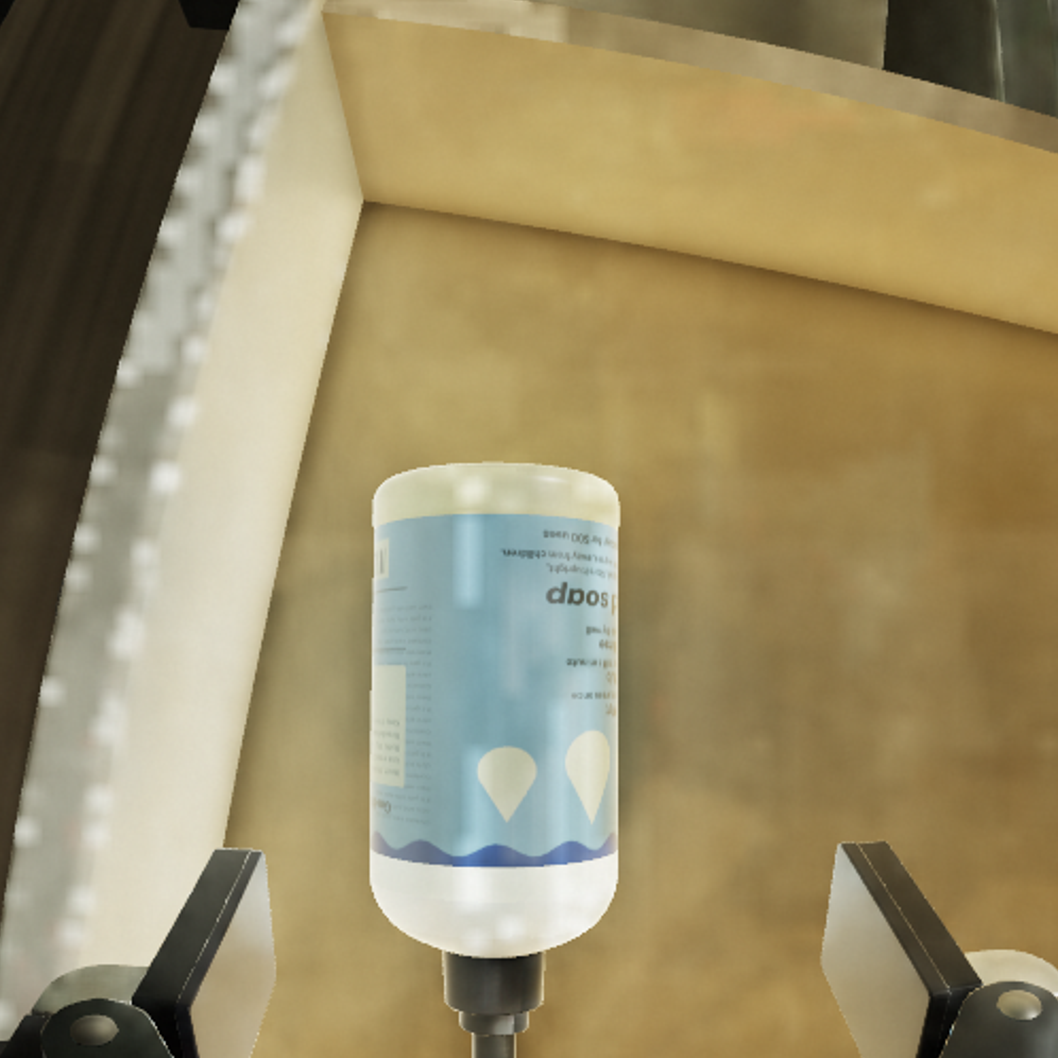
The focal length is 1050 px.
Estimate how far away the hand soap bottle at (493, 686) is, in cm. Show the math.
True size ~ 12.3 cm
Endpoints: (493, 463), (493, 958)
Size in pixels = 958 - 463 = 495 px
Distance from the camera = focal length * true size / size in pixels = 1050 * 12.3 / 495 = 26.1 cm
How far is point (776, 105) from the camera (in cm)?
25.4
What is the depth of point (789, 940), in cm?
29.0
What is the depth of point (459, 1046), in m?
0.282
